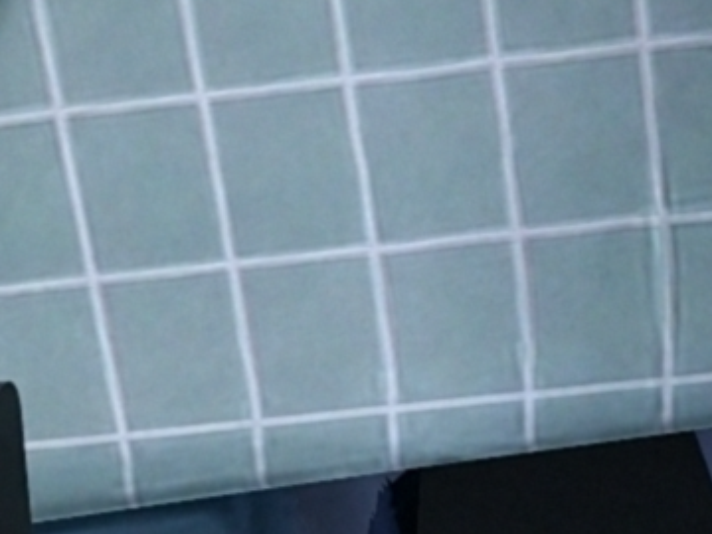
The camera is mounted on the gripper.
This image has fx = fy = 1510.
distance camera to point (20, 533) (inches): 6.0
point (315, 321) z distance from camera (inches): 16.5
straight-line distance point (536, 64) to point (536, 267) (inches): 2.2
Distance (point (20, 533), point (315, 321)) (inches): 10.5
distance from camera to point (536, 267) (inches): 16.2
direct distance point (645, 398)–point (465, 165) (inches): 3.3
